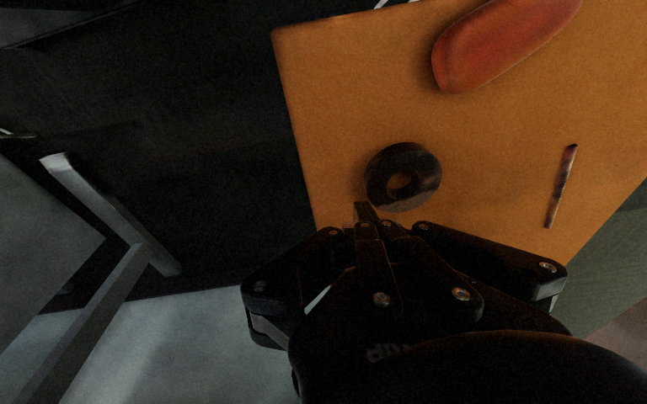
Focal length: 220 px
Which is nearer to us in this shot, the orange-red rounded block near (466, 63) or the pencil near (565, 164)? Answer: The orange-red rounded block.
Work out how far the surface at (601, 1) is from the camera's viewpoint. [inches] Answer: About 6.1 inches.
i need the depth for the surface at (136, 354)
[inches] Answer: About 37.9 inches.
What's the distance from my viewpoint to the surface at (188, 279) (inches)? Answer: About 48.1 inches.
